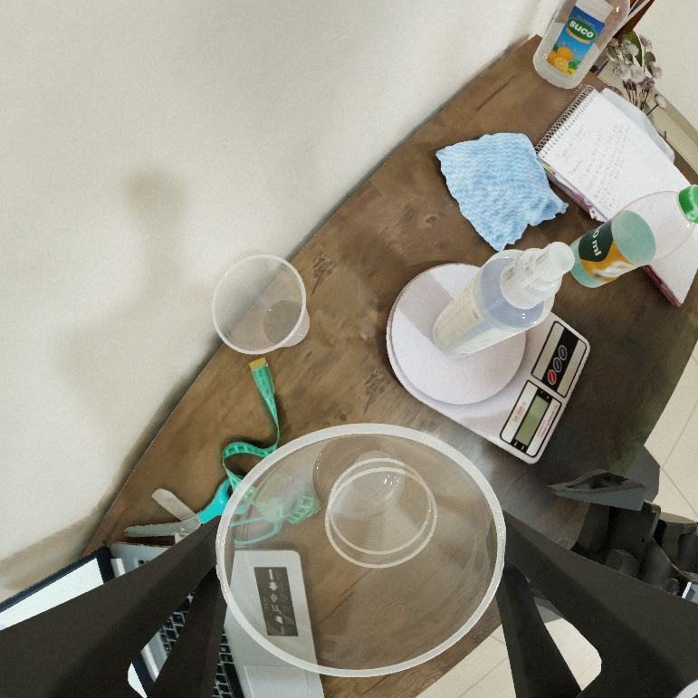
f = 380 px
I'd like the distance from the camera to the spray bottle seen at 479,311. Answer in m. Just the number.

0.215

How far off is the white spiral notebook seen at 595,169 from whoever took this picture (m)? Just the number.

0.389

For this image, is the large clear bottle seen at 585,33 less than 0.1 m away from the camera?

no

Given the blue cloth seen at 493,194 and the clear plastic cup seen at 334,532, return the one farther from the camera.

blue cloth

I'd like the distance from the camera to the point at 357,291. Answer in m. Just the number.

0.407

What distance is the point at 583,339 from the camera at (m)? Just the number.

0.379

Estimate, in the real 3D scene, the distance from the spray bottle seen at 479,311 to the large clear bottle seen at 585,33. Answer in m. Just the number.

0.456

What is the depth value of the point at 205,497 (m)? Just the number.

0.391

